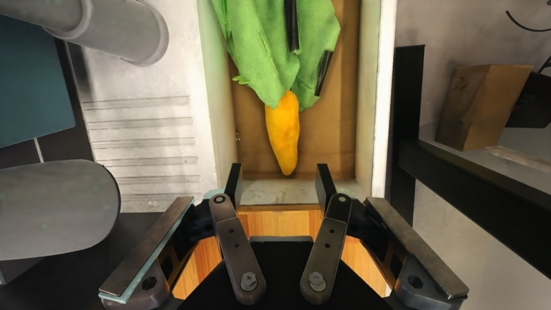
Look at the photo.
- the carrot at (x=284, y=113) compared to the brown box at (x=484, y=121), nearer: The carrot
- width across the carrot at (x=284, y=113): 3 cm
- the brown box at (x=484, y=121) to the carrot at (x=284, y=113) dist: 63 cm
